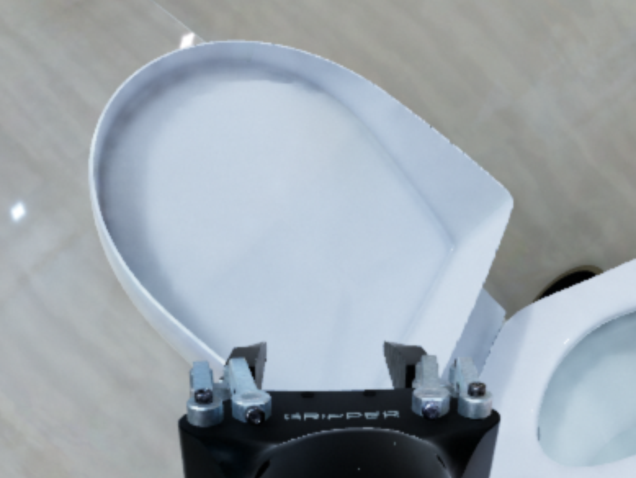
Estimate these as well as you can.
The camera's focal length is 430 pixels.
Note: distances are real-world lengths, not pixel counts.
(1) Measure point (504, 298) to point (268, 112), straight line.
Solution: About 0.818 m
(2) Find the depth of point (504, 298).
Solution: About 1.044 m
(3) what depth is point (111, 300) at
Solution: About 0.684 m
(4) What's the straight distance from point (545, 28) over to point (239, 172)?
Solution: About 0.553 m
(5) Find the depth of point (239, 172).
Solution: About 0.479 m
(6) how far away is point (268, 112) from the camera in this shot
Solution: About 0.526 m
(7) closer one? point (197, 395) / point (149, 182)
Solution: Point (197, 395)
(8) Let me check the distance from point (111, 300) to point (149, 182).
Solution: About 0.362 m
